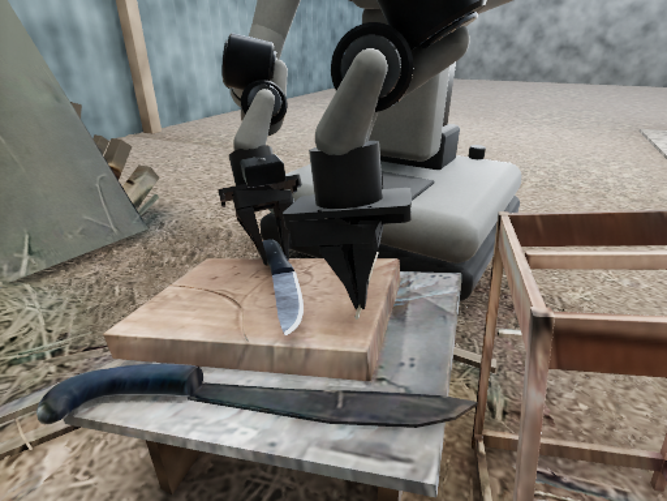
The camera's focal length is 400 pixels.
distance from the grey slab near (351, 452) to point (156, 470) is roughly 29.6 centimeters
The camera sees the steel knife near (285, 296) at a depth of 41.7 centimeters.
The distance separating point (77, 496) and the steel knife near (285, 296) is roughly 35.3 centimeters.
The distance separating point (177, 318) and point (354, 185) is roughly 25.9 centimeters.
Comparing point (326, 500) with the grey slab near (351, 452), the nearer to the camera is the grey slab near (351, 452).
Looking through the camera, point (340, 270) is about 33.9 centimeters away.
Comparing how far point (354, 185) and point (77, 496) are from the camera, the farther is point (77, 496).
